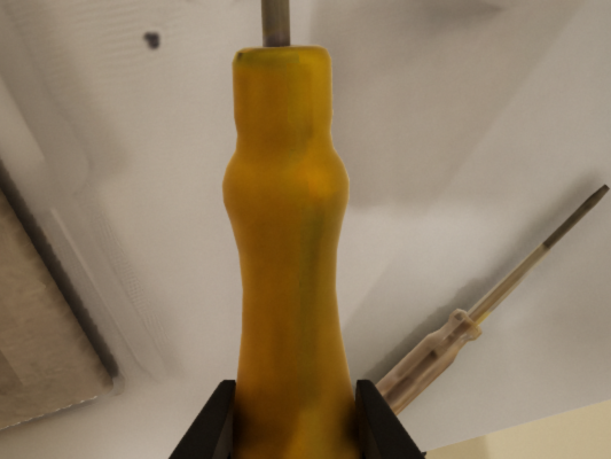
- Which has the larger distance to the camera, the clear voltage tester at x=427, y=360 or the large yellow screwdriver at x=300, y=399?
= clear voltage tester
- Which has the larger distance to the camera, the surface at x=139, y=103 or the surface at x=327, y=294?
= surface at x=139, y=103
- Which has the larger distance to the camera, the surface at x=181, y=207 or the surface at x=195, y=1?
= surface at x=181, y=207
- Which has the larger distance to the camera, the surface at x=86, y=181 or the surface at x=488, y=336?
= surface at x=488, y=336
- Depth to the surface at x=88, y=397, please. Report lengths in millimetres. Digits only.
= 180
